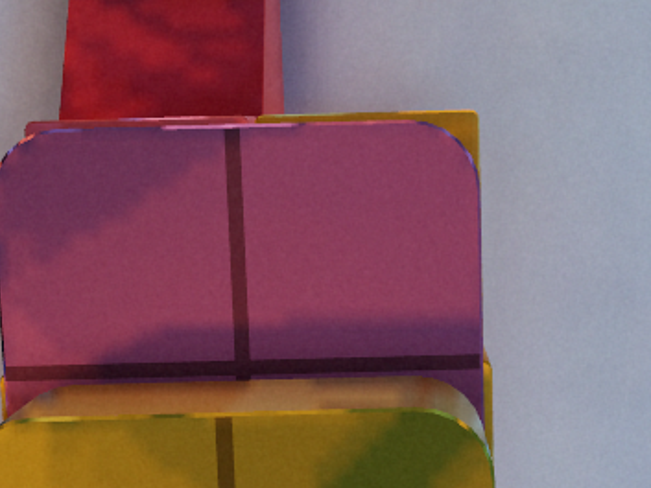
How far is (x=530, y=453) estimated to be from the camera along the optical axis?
239 millimetres

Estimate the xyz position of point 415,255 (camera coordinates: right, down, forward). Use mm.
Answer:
(11, 1, 160)

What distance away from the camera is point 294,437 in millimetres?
143

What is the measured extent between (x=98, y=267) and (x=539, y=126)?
10.1cm

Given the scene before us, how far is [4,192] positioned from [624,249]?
11.9 cm

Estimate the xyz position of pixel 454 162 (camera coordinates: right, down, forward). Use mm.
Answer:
(16, -10, 158)

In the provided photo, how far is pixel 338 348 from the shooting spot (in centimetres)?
16.1

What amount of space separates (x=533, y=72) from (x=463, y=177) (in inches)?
3.18

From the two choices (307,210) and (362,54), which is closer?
(307,210)

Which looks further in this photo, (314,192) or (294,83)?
(294,83)

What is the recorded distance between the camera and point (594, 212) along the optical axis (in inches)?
9.25

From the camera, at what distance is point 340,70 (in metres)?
0.235

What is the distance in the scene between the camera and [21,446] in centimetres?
14.5

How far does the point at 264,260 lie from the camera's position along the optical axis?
0.161 meters

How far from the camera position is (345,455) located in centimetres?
14.3

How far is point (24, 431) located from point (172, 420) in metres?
0.016

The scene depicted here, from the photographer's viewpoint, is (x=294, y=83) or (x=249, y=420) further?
(x=294, y=83)
